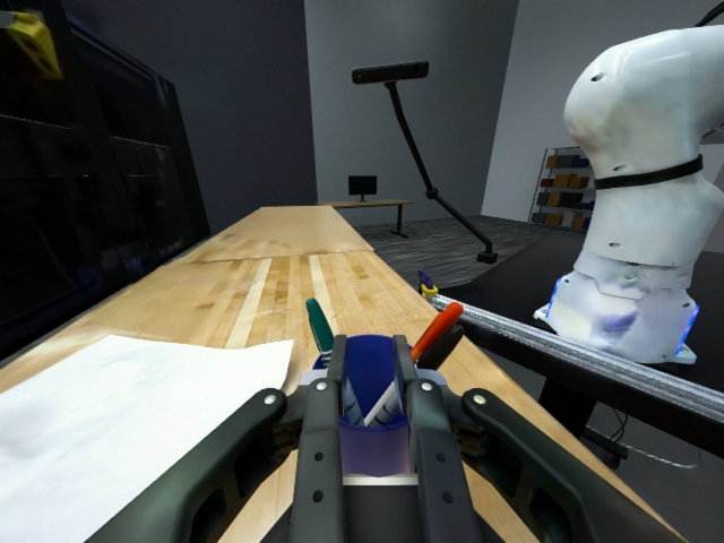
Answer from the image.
Query: Checking: how far is the spot at (631, 84) from my camera right now in centimeters? Use a full sentence.
Result: Looking through the camera, the spot at (631, 84) is about 24.5 cm away.
Query: Could you estimate how far the spot at (146, 356) is from the camera in centimeters? Use a full sentence.
Result: Looking through the camera, the spot at (146, 356) is about 30.5 cm away.
Query: How much more remote from the camera is the spot at (558, 264) than the spot at (623, 166) in centimeters? Use a full sentence.
Result: Relative to the spot at (623, 166), the spot at (558, 264) is further back by 47.8 cm.
Query: Quick one: depth of the spot at (669, 300) in centimeters? Use a full sentence.
Result: The camera is separated from the spot at (669, 300) by 30.9 cm.
Query: Estimate the distance between the camera and the spot at (91, 354). Use centimeters. Tell me briefly.
Result: The spot at (91, 354) sits 30.8 cm from the camera.
Query: distance from the spot at (623, 166) to the spot at (91, 354) in centimeters? Use a full sentence.
Result: The vector from the spot at (623, 166) to the spot at (91, 354) has a length of 71.2 cm.
Query: How far from the camera would you say the spot at (651, 344) is in centimeters? Use a full sentence.
Result: The spot at (651, 344) lies at roughly 32.3 cm from the camera.
